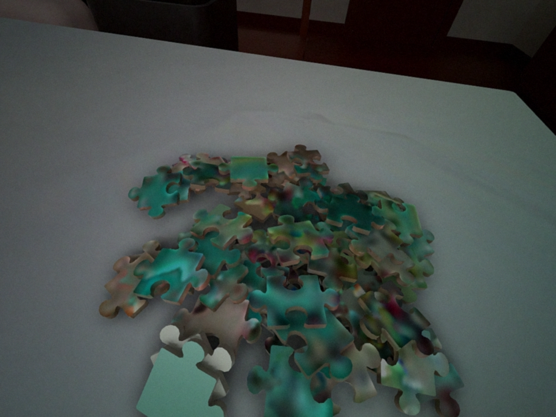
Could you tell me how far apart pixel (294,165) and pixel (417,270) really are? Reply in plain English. The distance separating pixel (294,165) and pixel (417,270) is roughly 2.2 inches.
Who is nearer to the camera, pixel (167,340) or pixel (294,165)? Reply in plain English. From the camera's viewpoint, the closer of pixel (167,340) and pixel (294,165) is pixel (167,340).
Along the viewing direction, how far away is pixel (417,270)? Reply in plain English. In this image, the depth of pixel (417,270) is roughly 3.0 inches.
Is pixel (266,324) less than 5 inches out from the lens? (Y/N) Y
